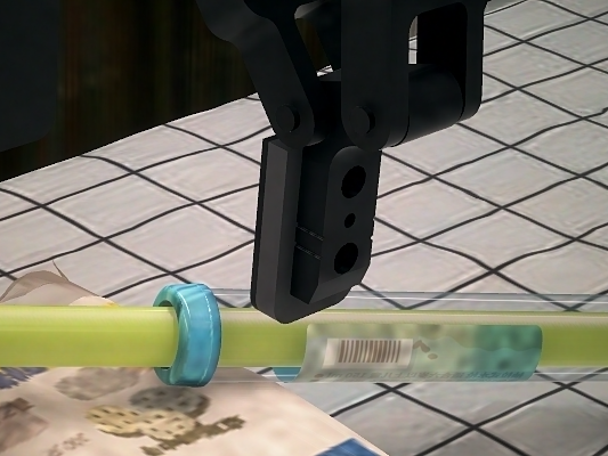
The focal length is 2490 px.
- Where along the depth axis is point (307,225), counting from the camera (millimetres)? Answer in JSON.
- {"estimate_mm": 463}
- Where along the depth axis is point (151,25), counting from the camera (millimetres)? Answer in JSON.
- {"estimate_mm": 1419}
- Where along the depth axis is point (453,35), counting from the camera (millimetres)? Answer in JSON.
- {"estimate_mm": 443}
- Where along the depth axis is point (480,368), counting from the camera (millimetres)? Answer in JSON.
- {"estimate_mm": 777}
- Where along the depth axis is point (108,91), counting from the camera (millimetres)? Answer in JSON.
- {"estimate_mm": 1440}
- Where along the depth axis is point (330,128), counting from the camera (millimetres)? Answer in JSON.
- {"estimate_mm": 450}
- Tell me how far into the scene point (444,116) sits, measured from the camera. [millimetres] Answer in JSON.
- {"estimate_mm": 443}
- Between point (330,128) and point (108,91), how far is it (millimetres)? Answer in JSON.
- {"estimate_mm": 999}
